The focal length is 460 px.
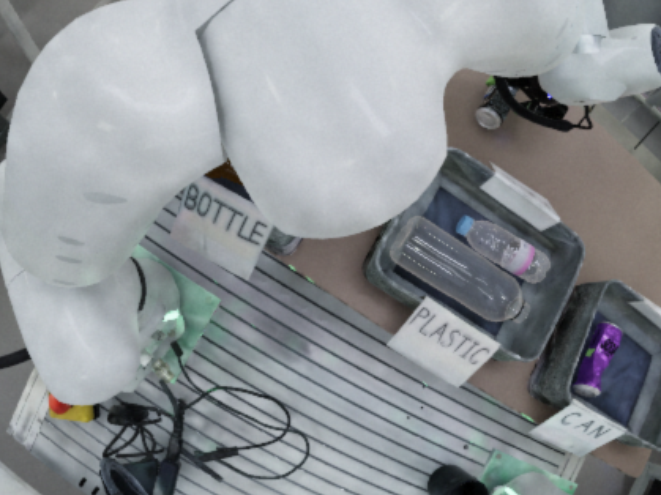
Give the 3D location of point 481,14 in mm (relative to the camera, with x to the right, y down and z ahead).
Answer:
(68, -111, 187)

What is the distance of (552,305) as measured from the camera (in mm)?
627

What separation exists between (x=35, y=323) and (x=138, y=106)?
0.871 feet

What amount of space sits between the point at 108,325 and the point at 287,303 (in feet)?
1.444

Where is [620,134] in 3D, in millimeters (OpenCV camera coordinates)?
(1454, -586, 1929)

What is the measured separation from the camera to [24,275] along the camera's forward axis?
339 mm

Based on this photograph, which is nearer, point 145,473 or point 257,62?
point 257,62

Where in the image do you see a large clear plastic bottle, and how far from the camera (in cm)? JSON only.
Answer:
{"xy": [458, 275], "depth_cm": 60.9}

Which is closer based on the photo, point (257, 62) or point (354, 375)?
point (257, 62)

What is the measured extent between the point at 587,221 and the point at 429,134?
718 mm

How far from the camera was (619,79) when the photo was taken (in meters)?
0.418

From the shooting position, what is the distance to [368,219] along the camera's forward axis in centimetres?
20.2

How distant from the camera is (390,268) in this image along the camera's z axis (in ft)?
2.185

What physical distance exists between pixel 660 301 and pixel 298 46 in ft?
3.021

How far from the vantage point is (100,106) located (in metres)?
0.169

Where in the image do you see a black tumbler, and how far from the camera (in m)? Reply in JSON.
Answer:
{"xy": [440, 486], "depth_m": 0.707}

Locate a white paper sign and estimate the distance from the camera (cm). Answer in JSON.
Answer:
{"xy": [576, 434], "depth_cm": 60.5}

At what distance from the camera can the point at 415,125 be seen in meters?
0.179

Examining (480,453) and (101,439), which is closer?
(101,439)

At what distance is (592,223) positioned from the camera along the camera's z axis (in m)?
0.757
